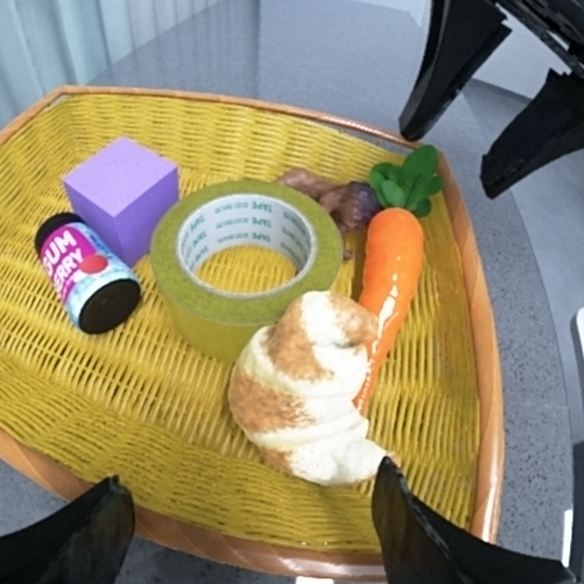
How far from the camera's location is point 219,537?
0.108 meters

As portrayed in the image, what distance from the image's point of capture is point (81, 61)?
0.418m

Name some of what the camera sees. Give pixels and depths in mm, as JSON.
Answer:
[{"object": "toy carrot", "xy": [387, 298], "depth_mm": 200}, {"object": "yellow tape", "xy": [305, 247], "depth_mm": 217}, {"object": "bottle", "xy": [90, 269], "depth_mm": 171}]

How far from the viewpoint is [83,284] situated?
16.6 cm

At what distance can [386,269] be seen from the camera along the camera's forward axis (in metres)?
0.207

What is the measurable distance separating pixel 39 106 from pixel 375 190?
0.973ft

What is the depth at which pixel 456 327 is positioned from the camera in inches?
7.29

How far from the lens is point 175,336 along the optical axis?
21.2cm

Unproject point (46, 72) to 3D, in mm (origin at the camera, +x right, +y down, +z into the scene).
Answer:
(-354, -312, 359)

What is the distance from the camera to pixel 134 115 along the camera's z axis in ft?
0.871

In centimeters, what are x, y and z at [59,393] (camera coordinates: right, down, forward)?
(-12.7, 6.0, 16.5)

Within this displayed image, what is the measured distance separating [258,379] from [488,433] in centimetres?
10.3

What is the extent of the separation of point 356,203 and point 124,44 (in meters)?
0.594

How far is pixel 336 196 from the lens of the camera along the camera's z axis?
0.245 m

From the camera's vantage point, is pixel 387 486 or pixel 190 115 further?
pixel 190 115

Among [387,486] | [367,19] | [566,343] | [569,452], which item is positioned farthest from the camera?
[566,343]

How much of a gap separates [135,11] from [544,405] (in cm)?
86.6

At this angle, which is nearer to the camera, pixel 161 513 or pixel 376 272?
pixel 161 513
